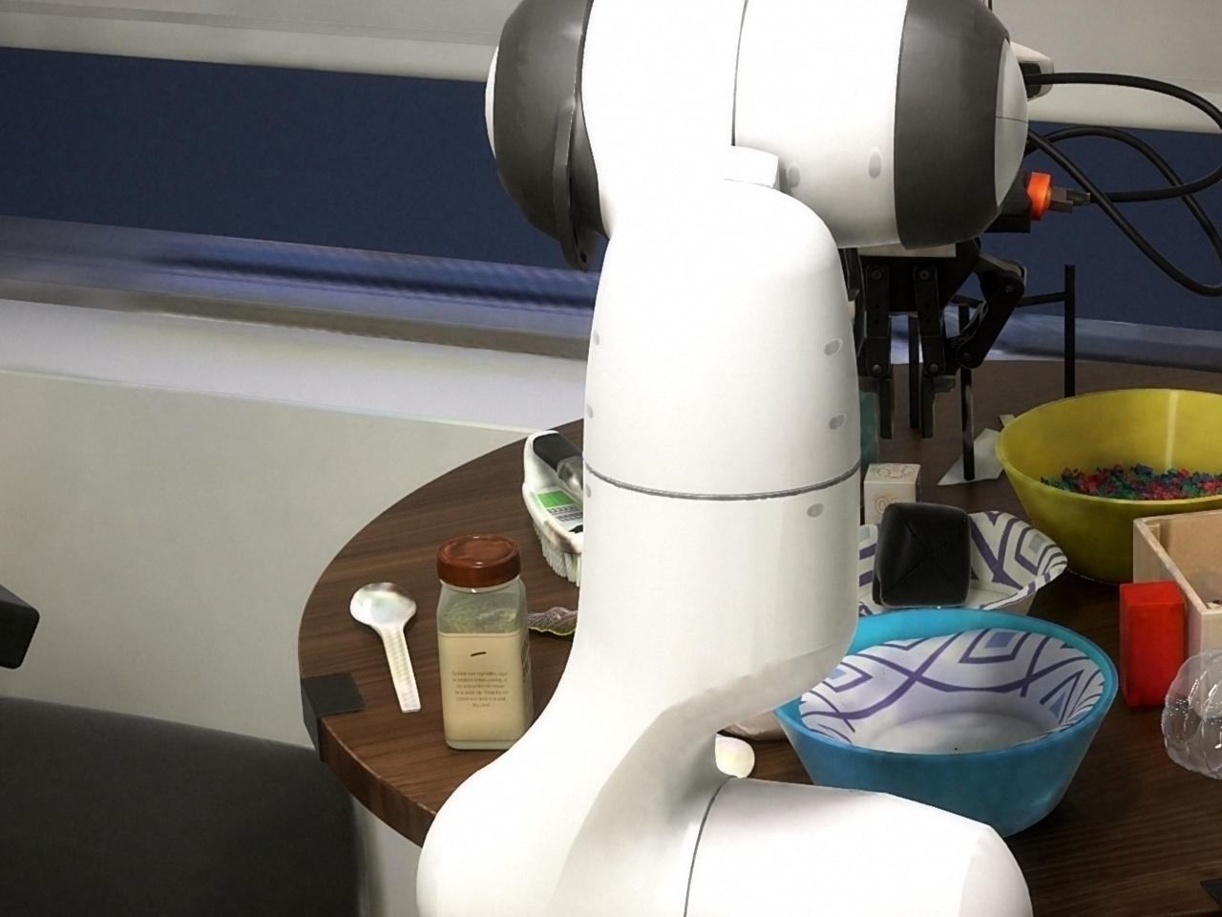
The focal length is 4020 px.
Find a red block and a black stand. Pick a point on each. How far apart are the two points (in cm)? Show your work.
Red block: pixel (1139, 662), depth ~ 211.2 cm
Black stand: pixel (1069, 355), depth ~ 246.4 cm
Gap across the image ~ 17.0 cm
Depth gap = 246.4 - 211.2 = 35.2 cm
Distance = sqrt(gap across the image**2 + depth gap**2) = sqrt(17.0**2 + 35.2**2) = 39.1 cm
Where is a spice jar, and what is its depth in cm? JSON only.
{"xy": [480, 684], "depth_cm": 209.4}
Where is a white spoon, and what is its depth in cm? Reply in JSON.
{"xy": [375, 602], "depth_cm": 228.2}
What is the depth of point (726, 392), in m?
1.534
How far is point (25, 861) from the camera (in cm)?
308.3
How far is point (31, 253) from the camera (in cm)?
349.3
